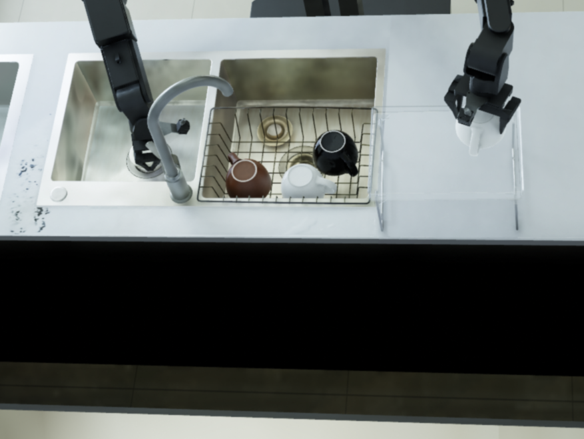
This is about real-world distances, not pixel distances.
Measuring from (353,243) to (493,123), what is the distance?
1.374ft

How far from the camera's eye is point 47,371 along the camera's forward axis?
11.686ft

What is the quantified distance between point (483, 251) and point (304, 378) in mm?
927

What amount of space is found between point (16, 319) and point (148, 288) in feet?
1.460

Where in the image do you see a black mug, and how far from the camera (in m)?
(331,147), 2.801 m

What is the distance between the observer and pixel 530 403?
3311 millimetres

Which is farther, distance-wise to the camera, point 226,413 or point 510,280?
point 226,413

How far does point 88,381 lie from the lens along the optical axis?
352.8 centimetres

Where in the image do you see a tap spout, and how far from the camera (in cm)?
[167, 98], 249.2 cm

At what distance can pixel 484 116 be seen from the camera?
2.501 m

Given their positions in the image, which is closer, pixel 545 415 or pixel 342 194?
pixel 342 194

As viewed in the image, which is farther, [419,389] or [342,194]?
[419,389]

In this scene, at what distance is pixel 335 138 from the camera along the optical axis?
9.226 feet

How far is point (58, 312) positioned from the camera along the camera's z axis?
316.2cm

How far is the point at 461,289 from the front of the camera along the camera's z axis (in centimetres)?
285.1

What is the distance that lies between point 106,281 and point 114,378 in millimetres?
628

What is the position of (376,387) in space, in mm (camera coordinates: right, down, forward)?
(231, 460, 3395)

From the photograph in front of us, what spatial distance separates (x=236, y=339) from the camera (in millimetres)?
3218

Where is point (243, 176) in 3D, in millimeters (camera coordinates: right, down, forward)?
(-109, -97, 2797)
